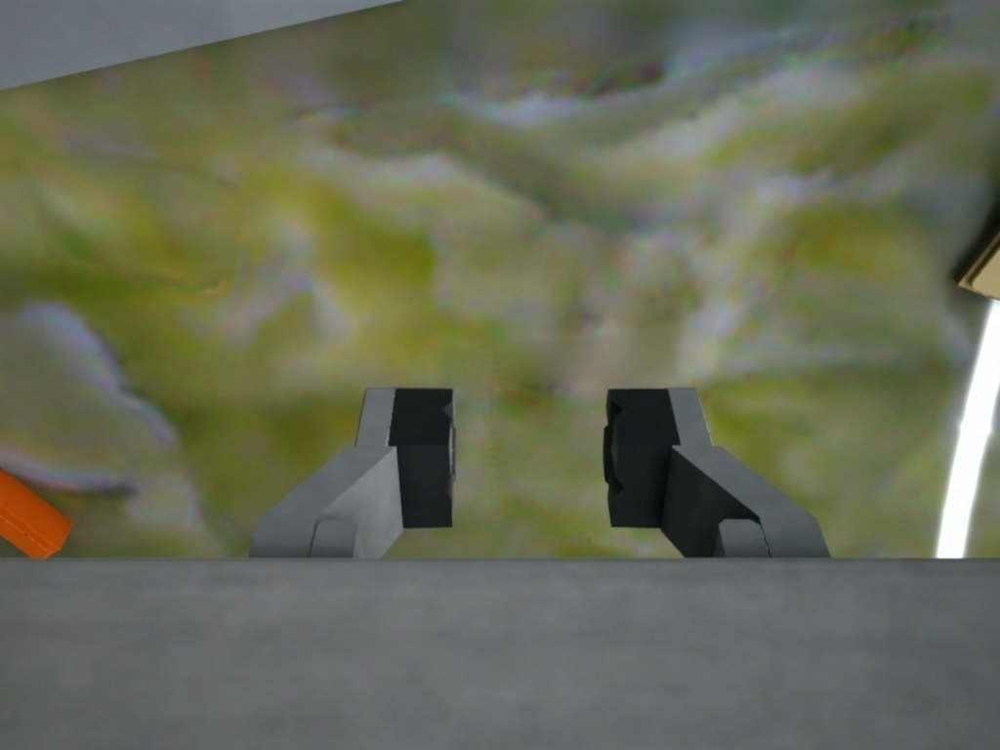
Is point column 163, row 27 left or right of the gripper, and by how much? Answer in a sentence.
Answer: Compared with the fingertips, point column 163, row 27 sits off to the side by 68mm to the left.
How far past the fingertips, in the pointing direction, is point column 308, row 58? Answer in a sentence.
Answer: The approach-axis offset between the TCP and point column 308, row 58 is 54mm.
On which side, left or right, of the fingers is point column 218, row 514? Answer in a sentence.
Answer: Horizontally, point column 218, row 514 is offset from the gripper to the left.
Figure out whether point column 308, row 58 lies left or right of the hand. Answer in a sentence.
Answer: Relative to the gripper, point column 308, row 58 is on the left.
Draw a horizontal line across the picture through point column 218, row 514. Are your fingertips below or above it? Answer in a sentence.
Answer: In the picture, the fingertips are above point column 218, row 514.
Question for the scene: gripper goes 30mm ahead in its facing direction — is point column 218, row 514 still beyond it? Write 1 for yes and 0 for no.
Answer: 1
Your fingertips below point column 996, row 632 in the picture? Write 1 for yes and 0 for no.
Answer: 0.
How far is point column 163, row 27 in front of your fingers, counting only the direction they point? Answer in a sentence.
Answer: Depth-wise, along the approach, point column 163, row 27 lies in front of the fingers by 52mm.
